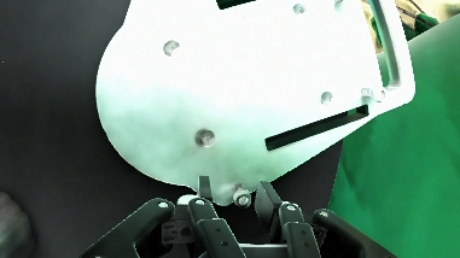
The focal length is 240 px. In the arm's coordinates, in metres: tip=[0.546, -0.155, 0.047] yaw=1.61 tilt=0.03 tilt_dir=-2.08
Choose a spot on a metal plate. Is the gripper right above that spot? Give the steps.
Metal plate: pixel (159, 80)
Going straight down, the gripper lands at: (229, 180)
Error right in the image ~ -0.059 m
Error up in the image ~ 0.070 m
Image right, in the arm's axes = (cos(yaw), sin(yaw)) = (cos(1.61), sin(1.61)) = (-0.039, 0.999)
Image up, in the arm's axes = (-sin(yaw), cos(yaw)) = (-0.999, -0.039)
Move = error right * image right + error up * image up = -0.059 * (-0.039, 0.999) + 0.070 * (-0.999, -0.039) = (-0.068, -0.062) m
Goal = tip + move = (0.546, -0.155) + (-0.068, -0.062) = (0.478, -0.217) m
Length of the move = sqrt((-0.068)**2 + (-0.062)**2) = 0.092 m
Lined up (within 0.02 m)? 0.092 >= 0.02, so no
